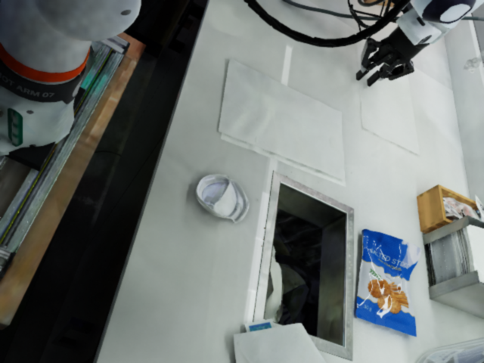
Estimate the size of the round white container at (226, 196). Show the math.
Physical size: about 9.2 cm
Edge pixels: (198, 184), (247, 209)
Size in the image = sqrt((247 - 198)^2 + (209 - 184)^2) = 55 px
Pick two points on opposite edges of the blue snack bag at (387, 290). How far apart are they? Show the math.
Physical size: about 16.4 cm
Edge pixels: (386, 326), (391, 235)
Size in the image = sqrt((391 - 386)^2 + (326 - 235)^2) = 91 px
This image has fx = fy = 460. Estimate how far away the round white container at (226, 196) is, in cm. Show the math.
Distance = focal length * physical size / size in the image = 460 * 9.2 / 55 = 76.9 cm
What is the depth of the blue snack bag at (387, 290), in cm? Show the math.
Distance = focal length * physical size / size in the image = 460 * 16.4 / 91 = 82.9 cm
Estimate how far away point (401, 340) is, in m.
0.813
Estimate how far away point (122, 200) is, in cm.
103.7
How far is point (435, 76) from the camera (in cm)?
133.6
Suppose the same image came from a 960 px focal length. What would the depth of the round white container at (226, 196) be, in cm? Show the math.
Distance = focal length * physical size / size in the image = 960 * 9.2 / 55 = 160.6 cm
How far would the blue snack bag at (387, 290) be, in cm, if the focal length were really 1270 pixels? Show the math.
Distance = focal length * physical size / size in the image = 1270 * 16.4 / 91 = 228.9 cm
